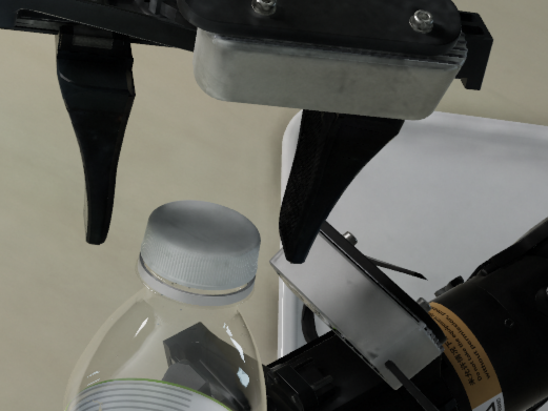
**Question:** please estimate depth for pixel [463, 392]
Reply in plain English.
**Answer:** It's 69.9 centimeters away.

**Question:** Is pixel [415, 179] more in the foreground than the white bottle cap located at [180, 229]?
**Answer:** no

**Question:** how far away is pixel [327, 144] from the white bottle cap located at [180, 229]
Reply in plain English.
**Answer:** The distance is about 6.1 centimeters.

**Question:** Report the depth value at pixel [413, 313]. Reply in plain English.
**Answer:** 62.9 centimeters or so.

